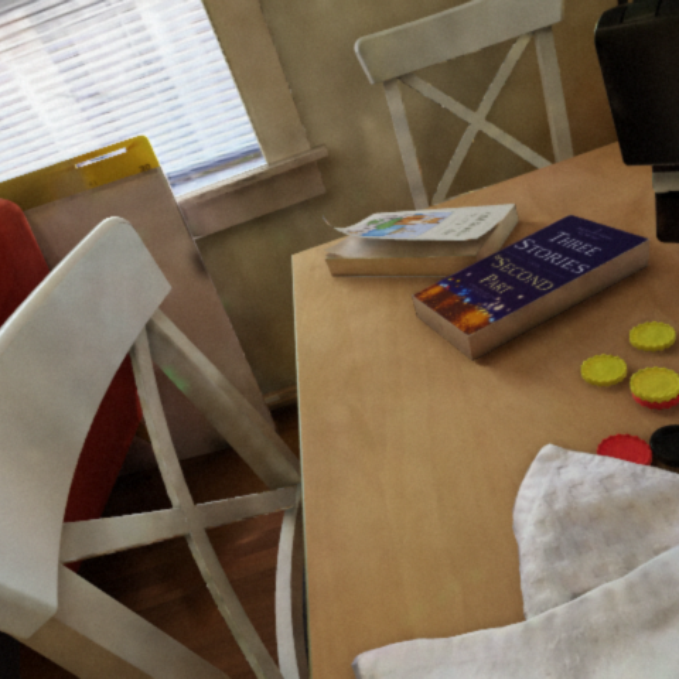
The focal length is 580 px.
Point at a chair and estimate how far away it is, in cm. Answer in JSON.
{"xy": [0, 535], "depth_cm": 30.9}
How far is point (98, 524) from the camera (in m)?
0.418
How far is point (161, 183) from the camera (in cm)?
138.6
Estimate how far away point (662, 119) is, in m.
0.194
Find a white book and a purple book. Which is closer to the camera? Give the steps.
White book: pixel (442, 248), depth: about 62.9 cm
Purple book: pixel (555, 272), depth: about 51.8 cm
Compare the depths: 51.8 < 62.9
Closer to the camera: purple book
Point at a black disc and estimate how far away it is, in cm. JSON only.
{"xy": [669, 446], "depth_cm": 36.2}
